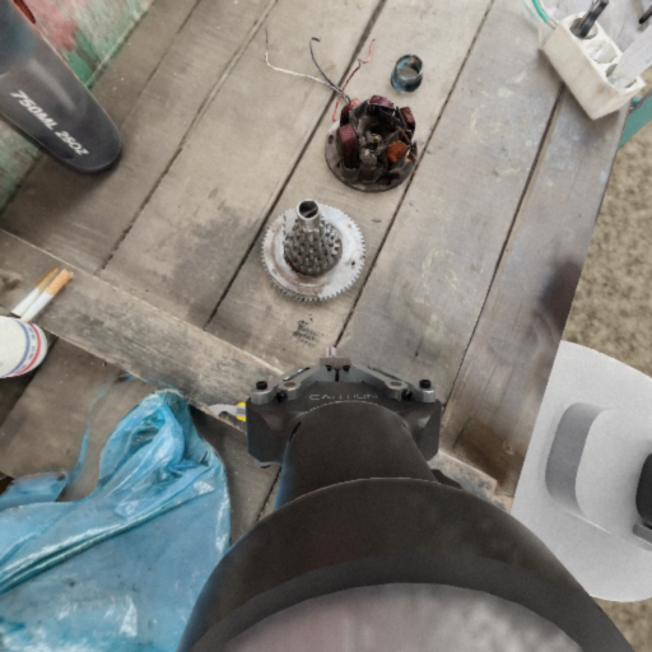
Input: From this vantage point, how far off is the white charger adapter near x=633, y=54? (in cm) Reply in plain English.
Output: Looks like 28 cm.
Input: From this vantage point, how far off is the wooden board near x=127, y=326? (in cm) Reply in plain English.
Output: Looks like 26 cm.
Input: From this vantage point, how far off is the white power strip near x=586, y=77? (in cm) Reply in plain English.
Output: Looks like 32 cm.
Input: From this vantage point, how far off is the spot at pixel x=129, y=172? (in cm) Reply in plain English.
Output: Looks like 31 cm.
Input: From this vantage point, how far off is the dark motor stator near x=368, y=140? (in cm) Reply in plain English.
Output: Looks like 27 cm.
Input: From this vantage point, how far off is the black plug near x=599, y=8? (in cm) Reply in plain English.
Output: Looks like 30 cm.
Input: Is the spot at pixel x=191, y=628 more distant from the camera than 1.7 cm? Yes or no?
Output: yes
